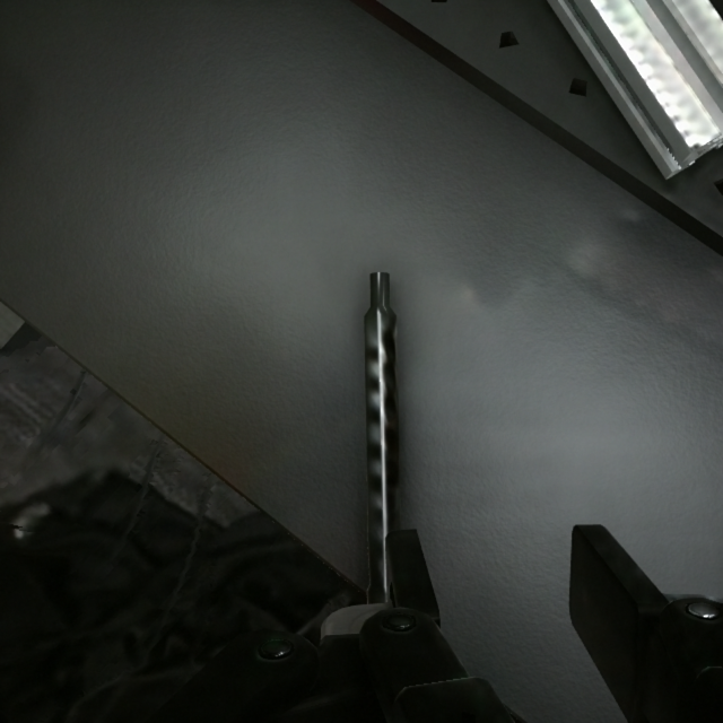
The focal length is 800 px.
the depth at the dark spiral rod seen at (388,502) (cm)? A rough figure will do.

24 centimeters.

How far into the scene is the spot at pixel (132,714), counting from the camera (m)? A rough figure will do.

1.11 meters.

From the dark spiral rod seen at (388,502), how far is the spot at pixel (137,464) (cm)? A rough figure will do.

95 centimeters.

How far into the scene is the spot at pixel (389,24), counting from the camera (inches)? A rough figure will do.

10 inches.

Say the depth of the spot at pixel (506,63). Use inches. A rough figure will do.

9 inches.

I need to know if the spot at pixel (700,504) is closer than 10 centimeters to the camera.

Nope.

